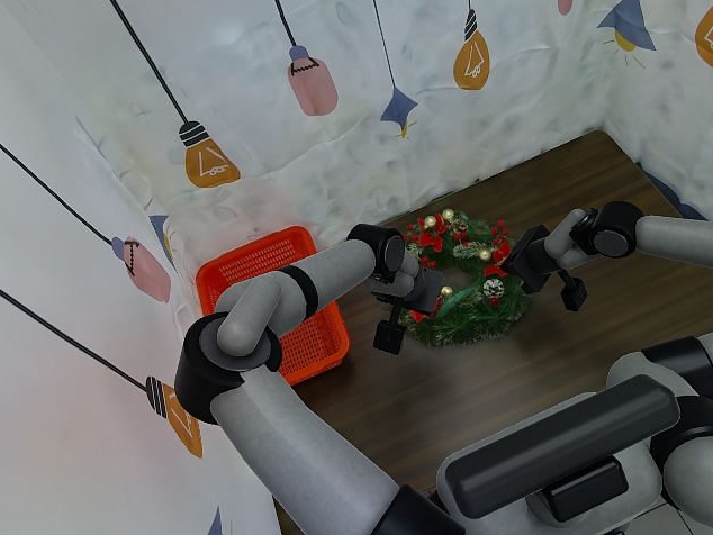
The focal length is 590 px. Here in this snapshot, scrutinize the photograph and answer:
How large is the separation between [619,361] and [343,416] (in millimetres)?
588

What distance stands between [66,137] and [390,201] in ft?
2.32

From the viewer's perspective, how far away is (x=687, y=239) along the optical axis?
0.74 m

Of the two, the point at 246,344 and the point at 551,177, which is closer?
the point at 246,344

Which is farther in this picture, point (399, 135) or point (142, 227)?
point (399, 135)

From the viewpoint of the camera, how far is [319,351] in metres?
1.21

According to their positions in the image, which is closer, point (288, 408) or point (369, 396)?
point (288, 408)

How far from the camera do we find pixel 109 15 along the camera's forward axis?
80.1 centimetres

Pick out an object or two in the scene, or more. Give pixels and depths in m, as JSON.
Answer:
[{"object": "red plastic basket", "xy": [219, 281], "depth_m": 1.297}]

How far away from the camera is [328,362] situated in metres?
1.09

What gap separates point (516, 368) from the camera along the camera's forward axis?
44.34 inches

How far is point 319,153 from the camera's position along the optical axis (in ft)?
3.72

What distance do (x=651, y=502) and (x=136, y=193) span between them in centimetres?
91.1

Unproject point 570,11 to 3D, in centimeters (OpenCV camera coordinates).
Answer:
(40.0, -47.7, 107.5)

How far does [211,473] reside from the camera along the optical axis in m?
0.86

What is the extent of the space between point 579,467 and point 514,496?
0.05m

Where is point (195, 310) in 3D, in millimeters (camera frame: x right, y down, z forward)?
(-292, 78, 1090)

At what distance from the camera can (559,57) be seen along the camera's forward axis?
1120 millimetres
